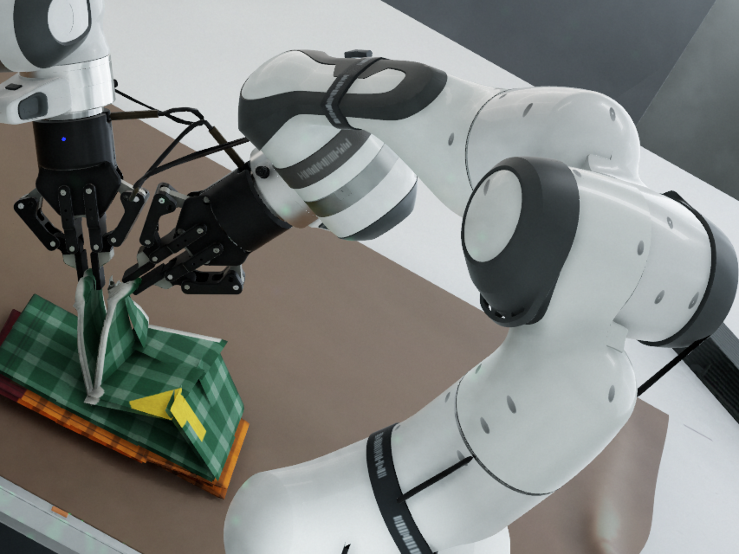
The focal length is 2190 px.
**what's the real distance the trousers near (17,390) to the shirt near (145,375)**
0.4 feet.

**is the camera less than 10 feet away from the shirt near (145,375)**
Yes.

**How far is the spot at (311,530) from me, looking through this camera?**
5.5 feet.

